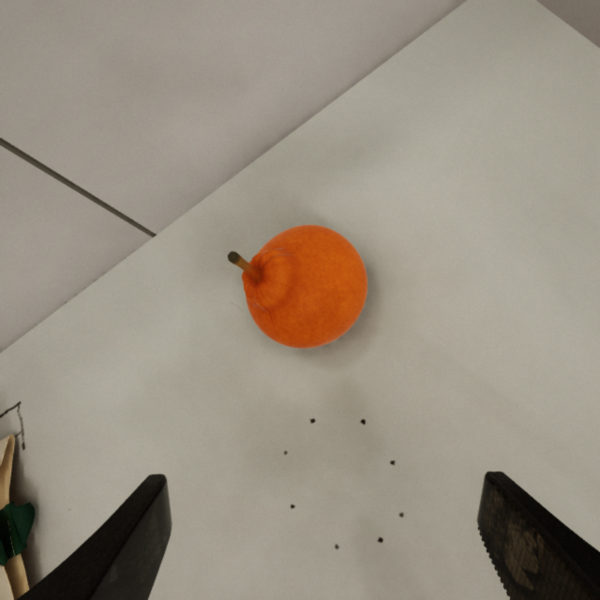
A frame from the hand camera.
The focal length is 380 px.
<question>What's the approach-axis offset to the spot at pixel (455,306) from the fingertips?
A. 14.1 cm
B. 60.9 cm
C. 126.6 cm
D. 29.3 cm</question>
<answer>A</answer>
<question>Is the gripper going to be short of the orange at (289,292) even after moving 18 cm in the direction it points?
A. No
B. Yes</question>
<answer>A</answer>
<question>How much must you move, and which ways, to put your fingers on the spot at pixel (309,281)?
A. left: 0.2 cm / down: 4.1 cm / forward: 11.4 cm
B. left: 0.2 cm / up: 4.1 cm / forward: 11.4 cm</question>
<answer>B</answer>
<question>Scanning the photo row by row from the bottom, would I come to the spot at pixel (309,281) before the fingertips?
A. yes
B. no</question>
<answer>B</answer>
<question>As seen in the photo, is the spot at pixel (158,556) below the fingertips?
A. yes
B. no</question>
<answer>A</answer>
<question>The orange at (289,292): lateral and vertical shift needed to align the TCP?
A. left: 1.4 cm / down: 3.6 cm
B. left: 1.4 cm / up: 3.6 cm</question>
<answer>B</answer>
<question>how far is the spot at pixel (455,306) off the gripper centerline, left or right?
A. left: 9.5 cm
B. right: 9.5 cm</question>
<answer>B</answer>
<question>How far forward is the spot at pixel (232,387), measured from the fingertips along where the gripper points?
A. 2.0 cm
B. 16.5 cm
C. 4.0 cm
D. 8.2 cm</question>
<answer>B</answer>
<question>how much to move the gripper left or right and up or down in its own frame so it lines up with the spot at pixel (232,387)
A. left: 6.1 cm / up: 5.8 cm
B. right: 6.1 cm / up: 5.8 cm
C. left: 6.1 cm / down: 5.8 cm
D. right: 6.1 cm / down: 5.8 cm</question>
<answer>C</answer>
